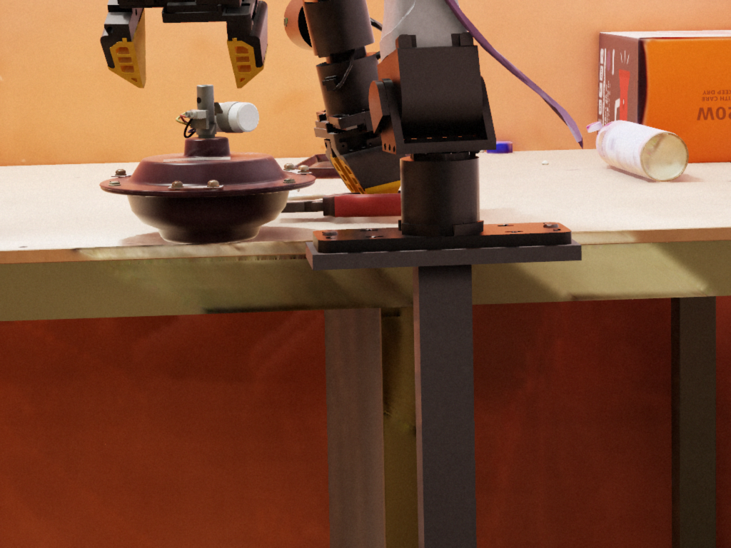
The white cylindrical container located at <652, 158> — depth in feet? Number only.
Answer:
7.9
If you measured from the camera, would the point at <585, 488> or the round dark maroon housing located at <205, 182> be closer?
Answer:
round dark maroon housing located at <205, 182>
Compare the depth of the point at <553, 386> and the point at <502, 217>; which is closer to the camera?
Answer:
point at <502, 217>
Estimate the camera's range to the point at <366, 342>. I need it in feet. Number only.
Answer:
7.3
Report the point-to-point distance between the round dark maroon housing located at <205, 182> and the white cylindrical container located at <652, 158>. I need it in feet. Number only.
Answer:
2.1
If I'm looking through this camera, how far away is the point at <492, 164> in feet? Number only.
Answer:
8.6
